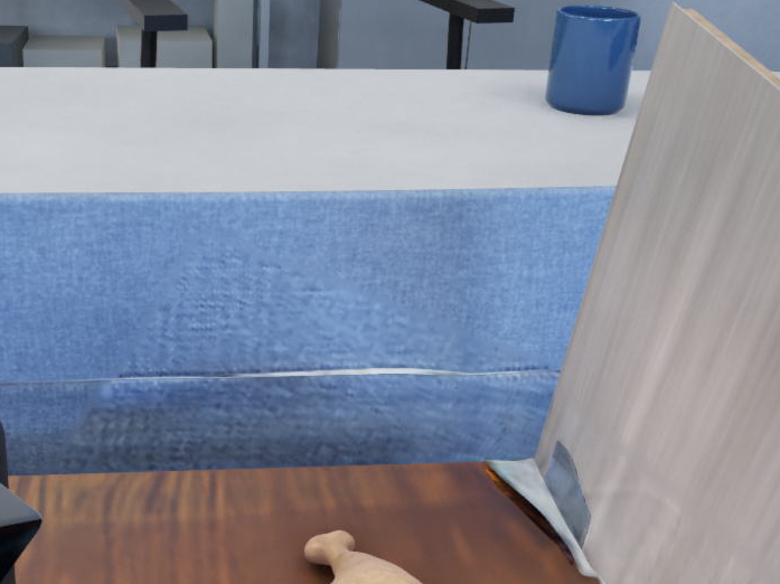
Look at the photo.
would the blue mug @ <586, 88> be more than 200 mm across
No.
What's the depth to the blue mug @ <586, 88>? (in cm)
Around 104.1 cm.
